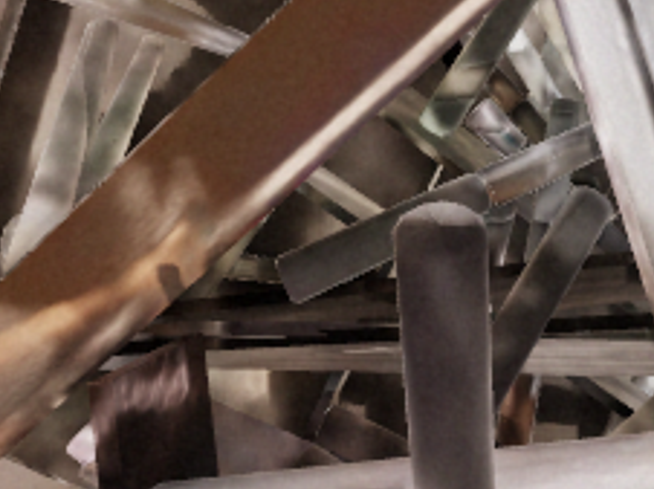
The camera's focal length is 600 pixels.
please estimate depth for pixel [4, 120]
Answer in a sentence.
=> Pixel [4, 120] sits about 29.8 cm away.
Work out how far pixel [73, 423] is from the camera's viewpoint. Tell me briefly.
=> 23.3 cm, roughly.
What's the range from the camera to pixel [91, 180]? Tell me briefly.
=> Looks like 26.3 cm.
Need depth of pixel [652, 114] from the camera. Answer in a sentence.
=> I'd say 14.2 cm.
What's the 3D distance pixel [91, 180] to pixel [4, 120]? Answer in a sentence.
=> My estimate is 6.7 cm.
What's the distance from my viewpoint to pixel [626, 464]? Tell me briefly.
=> About 12.5 cm.
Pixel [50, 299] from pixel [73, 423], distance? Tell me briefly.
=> Close to 6.1 cm.
